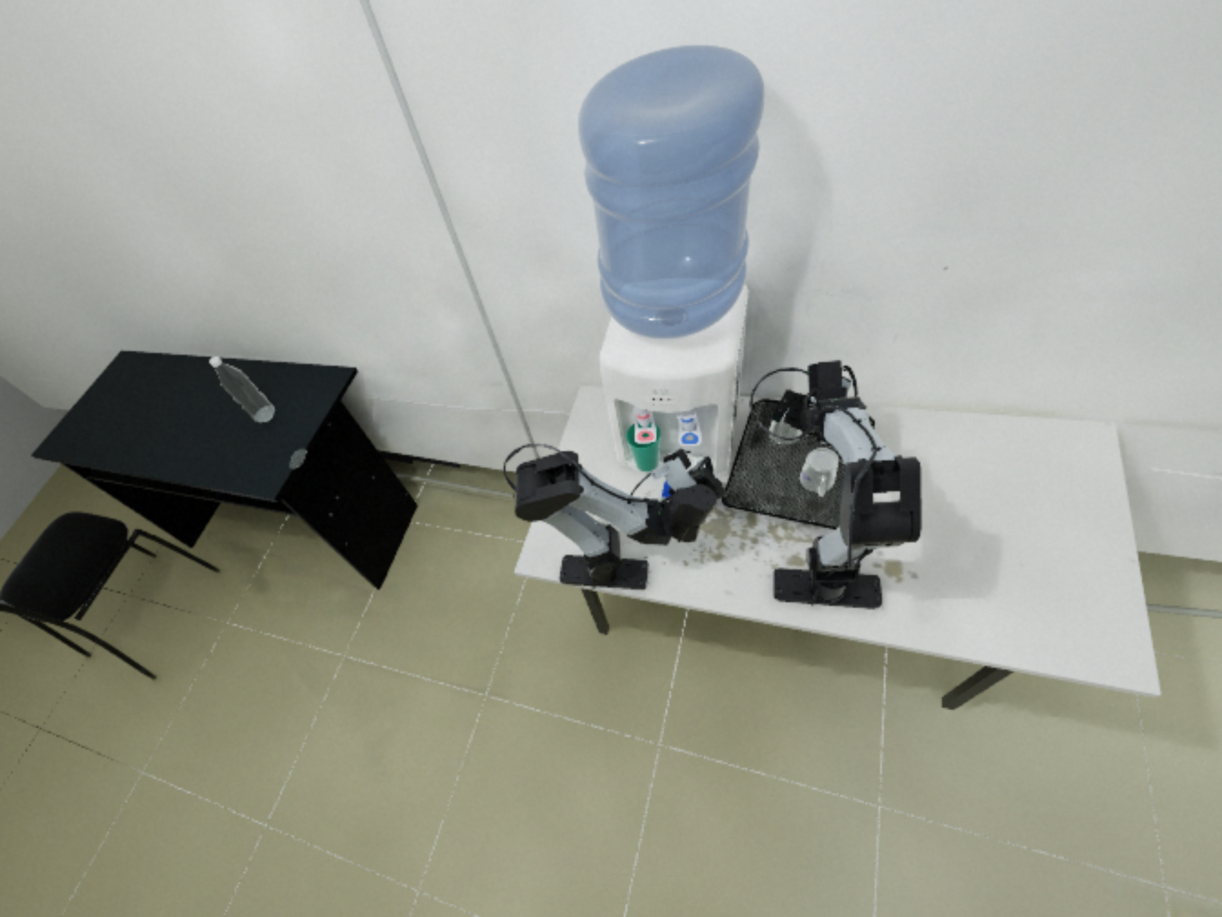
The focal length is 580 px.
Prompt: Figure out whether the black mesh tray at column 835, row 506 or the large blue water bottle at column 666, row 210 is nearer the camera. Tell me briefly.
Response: The large blue water bottle, I think.

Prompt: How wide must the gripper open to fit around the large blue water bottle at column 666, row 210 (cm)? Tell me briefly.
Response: About 24.7 centimeters, judging by the image.

